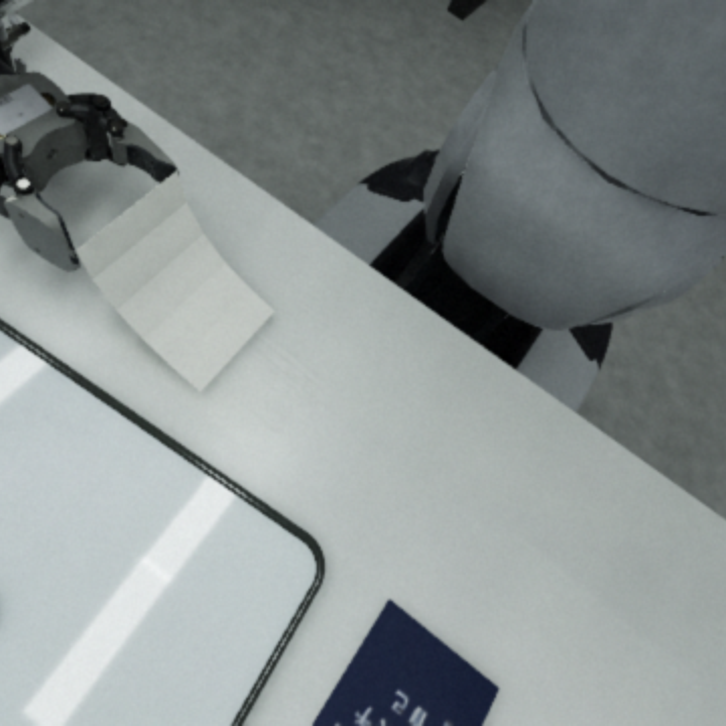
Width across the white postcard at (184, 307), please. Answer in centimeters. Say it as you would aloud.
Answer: nine centimetres
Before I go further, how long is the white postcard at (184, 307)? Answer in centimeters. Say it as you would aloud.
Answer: thirteen centimetres
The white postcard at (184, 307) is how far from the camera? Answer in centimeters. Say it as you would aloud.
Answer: forty centimetres
